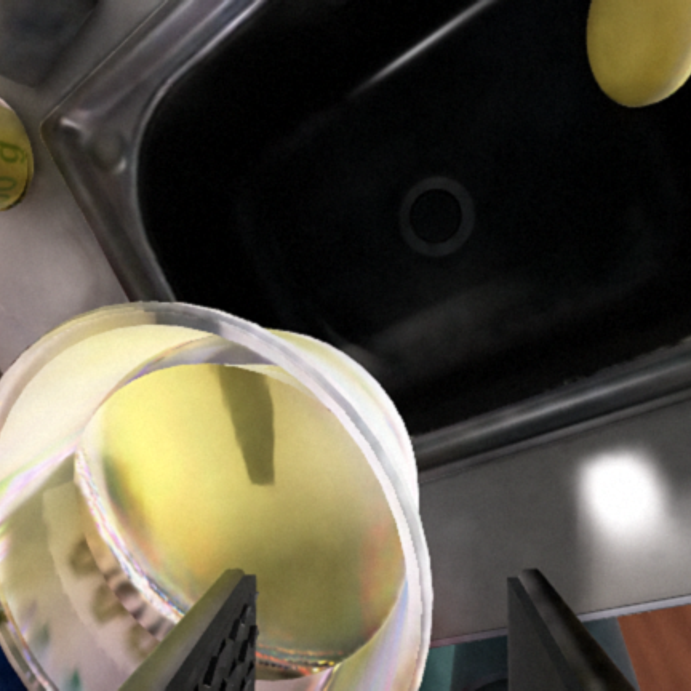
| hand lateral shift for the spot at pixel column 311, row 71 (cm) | left 6.7 |
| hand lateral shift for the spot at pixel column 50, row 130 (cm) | left 26.7 |
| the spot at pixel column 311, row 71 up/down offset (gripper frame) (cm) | up 29.7 |
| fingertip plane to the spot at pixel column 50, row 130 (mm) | 233 |
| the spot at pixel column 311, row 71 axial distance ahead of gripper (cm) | 25.7 |
